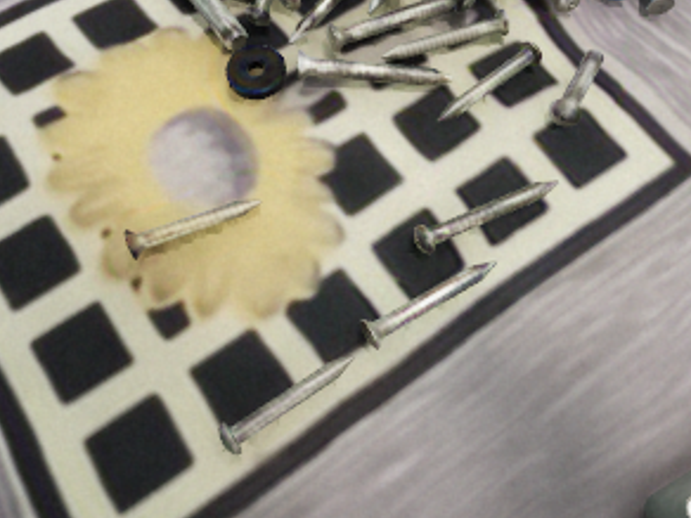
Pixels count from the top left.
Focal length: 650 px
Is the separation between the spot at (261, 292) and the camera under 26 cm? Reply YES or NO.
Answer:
YES
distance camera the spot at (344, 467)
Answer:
Around 10.4 cm
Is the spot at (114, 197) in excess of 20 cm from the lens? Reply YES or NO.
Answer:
NO
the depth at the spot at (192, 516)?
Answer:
Around 10.2 cm
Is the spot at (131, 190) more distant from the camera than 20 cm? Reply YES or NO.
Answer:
NO
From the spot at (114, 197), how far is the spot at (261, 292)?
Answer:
Around 3.4 cm
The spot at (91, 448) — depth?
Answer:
Around 10.5 cm
